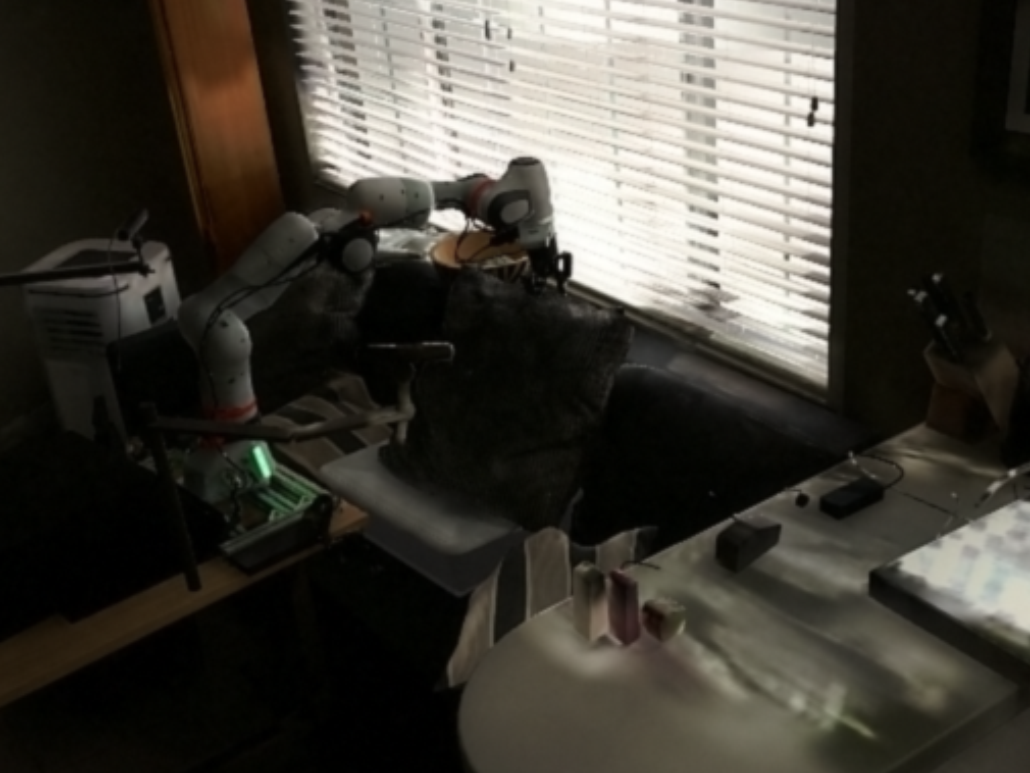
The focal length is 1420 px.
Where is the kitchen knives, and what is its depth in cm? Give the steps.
Pixel: (949, 304)
Endpoints: (922, 275), (964, 359)
Size in pixels = √((964 - 922)² + (359 - 275)²) = 94 px
Real size ≈ 16.9 cm
Depth = focal length × real size / size in pixels = 1420 × 16.9 / 94 = 255.3 cm
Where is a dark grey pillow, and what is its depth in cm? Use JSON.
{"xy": [541, 433], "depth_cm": 318.8}
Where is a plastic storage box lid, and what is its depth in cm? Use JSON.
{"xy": [364, 478], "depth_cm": 345.8}
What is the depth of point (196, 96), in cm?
442.6
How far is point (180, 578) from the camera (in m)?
2.893
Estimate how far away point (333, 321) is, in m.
3.979
